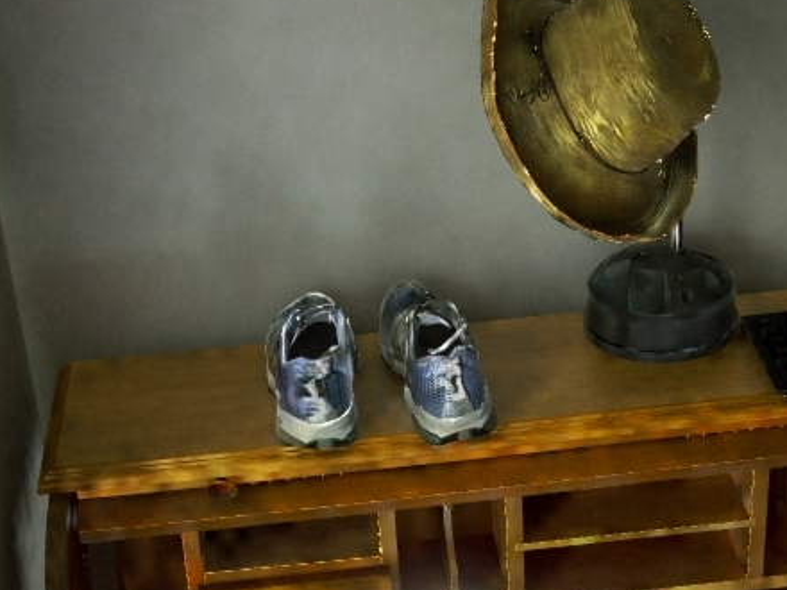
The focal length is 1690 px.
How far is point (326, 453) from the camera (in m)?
1.729
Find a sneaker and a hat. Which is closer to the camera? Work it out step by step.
Sneaker: pixel (456, 403), depth ≈ 168.0 cm
Hat: pixel (630, 83), depth ≈ 150.7 cm
Comparison: 150.7 < 168.0
Closer: hat
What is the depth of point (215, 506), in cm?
173.0
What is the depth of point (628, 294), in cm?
187.9
